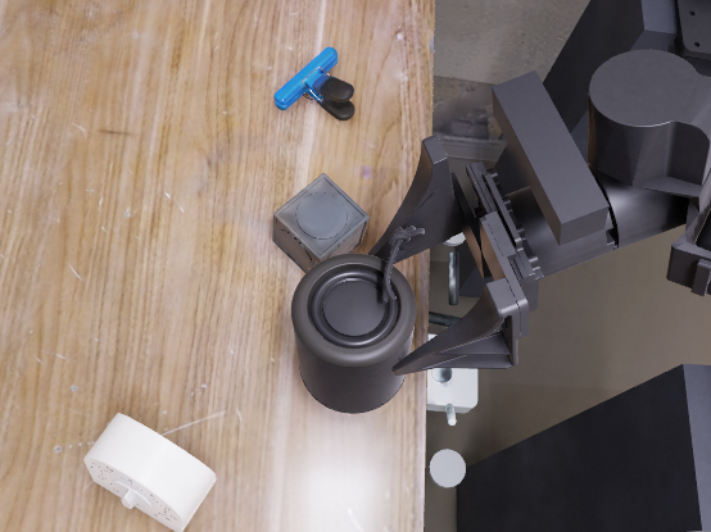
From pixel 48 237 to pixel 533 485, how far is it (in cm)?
69.7

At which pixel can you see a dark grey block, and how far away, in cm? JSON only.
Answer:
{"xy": [300, 230], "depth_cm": 60.1}

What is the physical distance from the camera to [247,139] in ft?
2.248

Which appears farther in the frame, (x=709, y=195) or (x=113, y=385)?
(x=113, y=385)

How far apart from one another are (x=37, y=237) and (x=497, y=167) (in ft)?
2.877

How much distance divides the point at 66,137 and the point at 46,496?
0.965ft

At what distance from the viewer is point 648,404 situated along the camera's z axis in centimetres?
71.2

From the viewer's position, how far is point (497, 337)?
0.475 m

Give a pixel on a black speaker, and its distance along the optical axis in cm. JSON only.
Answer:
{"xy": [347, 360], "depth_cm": 46.8}

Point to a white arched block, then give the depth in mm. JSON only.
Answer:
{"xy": [146, 476], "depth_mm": 493}

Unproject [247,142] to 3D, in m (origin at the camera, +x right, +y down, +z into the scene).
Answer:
(-0.095, -0.109, 0.684)

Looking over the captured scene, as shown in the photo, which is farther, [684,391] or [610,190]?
[684,391]

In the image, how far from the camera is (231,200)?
66.2 cm

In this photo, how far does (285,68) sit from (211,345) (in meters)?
0.271

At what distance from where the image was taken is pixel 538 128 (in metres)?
0.390

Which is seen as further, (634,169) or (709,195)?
(709,195)

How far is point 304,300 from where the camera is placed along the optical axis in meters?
0.485

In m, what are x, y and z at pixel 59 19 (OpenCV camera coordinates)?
(-0.264, -0.221, 0.707)

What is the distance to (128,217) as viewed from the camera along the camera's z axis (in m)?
0.646

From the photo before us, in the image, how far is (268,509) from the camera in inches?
22.61
